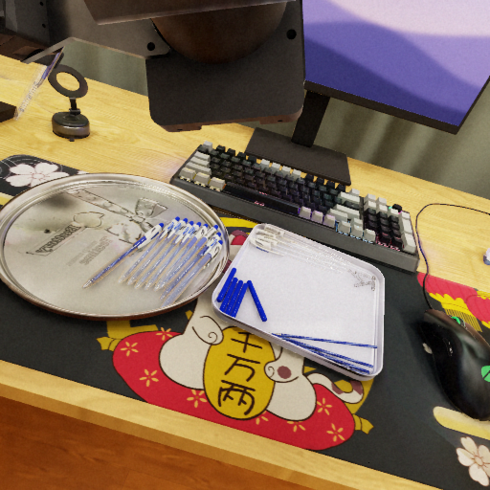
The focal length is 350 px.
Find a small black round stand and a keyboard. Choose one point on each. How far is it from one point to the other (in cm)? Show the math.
Small black round stand: at (68, 128), depth ≈ 57.1 cm
Keyboard: at (391, 229), depth ≈ 54.1 cm
Gap in the image plane ≈ 53.6 cm
Depth gap = 57.1 − 54.1 = 3.0 cm
Straight-line distance = √(gap in the image plane² + depth gap²) = √(53.6² + 3.0²) = 53.7 cm
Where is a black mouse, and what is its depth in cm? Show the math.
Location: (467, 358)
Opposite edges: (447, 315), (484, 420)
Size in pixels = √((484 − 447)² + (420 − 315)²) = 111 px
Actual size ≈ 11.2 cm
Distance from the camera = focal length × actual size / size in pixels = 350 × 11.2 / 111 = 35.3 cm
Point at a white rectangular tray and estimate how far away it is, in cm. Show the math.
Location: (322, 292)
Opposite edges: (231, 263), (383, 331)
Size in pixels = √((383 − 231)² + (331 − 263)²) = 167 px
Actual size ≈ 19.0 cm
Distance from the camera = focal length × actual size / size in pixels = 350 × 19.0 / 167 = 39.8 cm
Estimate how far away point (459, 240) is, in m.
0.632
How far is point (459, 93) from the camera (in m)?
0.641
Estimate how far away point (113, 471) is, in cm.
87.9
